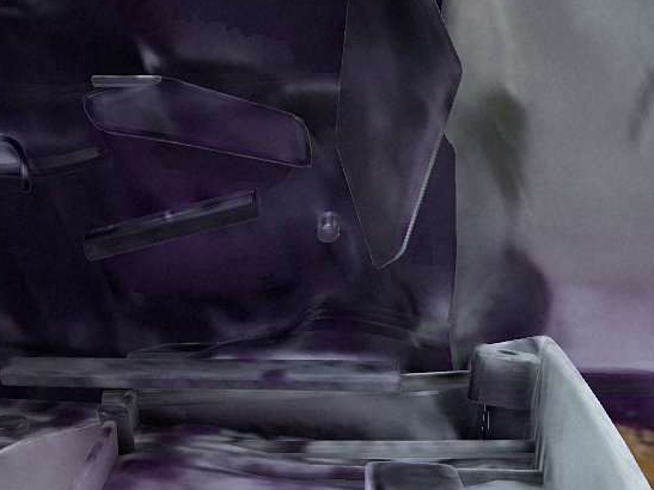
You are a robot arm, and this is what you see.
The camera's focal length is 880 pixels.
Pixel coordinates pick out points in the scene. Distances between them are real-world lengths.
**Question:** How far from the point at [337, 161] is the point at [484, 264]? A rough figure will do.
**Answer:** about 4 cm

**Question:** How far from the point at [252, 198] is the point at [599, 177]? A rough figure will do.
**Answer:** about 7 cm

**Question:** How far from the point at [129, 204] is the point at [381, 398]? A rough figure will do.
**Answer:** about 6 cm

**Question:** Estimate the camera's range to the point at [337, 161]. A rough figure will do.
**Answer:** about 17 cm

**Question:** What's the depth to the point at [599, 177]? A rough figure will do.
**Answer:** about 17 cm

